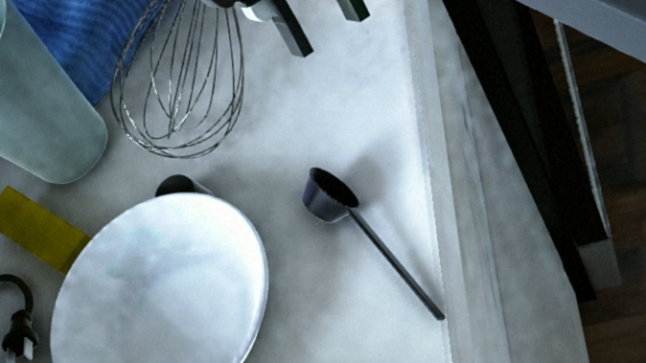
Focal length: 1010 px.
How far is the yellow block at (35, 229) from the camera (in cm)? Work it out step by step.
Real size: about 2.7 cm
Edge pixels: (24, 247), (48, 210)
Apparent size = sqrt((48 - 24)^2 + (247 - 210)^2) = 44 px
Distance = focal length * real size / apparent size = 1010 * 2.7 / 44 = 62.0 cm
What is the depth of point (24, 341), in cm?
59.9
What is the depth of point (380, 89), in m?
0.621
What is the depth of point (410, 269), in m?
0.558
